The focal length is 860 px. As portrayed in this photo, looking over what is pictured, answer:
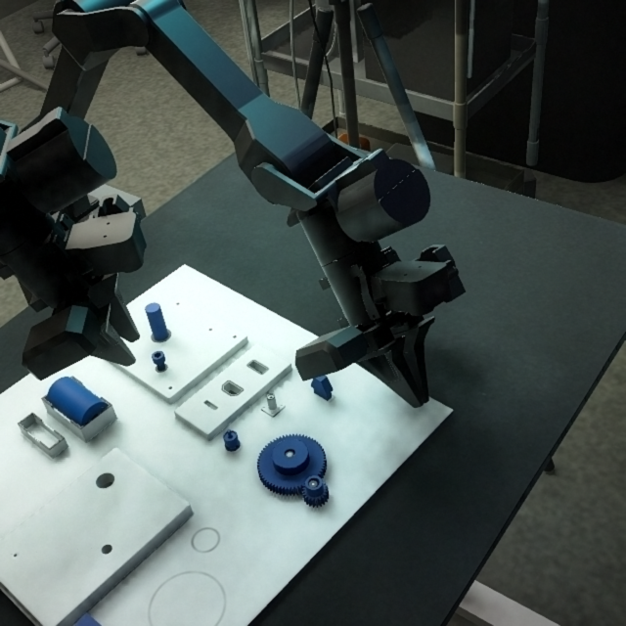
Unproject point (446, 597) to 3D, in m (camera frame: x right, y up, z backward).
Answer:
(0.105, -0.223, -0.677)

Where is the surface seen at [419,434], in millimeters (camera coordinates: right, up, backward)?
(97, -112, -792)

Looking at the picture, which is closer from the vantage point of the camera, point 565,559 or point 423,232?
point 423,232

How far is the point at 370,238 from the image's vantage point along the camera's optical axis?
2.423 feet

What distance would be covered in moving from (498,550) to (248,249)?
94.0 cm

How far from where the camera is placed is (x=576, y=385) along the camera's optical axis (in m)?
0.824

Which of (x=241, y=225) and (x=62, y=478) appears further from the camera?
(x=241, y=225)

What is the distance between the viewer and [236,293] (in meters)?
0.969

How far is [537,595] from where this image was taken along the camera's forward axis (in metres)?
1.597

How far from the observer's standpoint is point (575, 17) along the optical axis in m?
2.277

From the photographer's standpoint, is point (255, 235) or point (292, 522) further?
point (255, 235)

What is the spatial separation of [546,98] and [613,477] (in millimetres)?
1169

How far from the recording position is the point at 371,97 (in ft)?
6.819

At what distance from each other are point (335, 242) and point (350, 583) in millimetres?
290

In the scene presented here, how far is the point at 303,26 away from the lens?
2.397 metres

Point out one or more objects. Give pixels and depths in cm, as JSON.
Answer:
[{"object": "light stand", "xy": [387, 67], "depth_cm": 137.3}, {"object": "smooth blue cylinder", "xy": [153, 308], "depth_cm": 88.9}, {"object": "large blue cylinder", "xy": [84, 410], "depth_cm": 81.6}, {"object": "cart", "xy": [418, 102], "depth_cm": 200.0}]

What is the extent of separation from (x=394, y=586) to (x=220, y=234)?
525mm

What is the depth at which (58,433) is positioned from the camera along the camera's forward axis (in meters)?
0.823
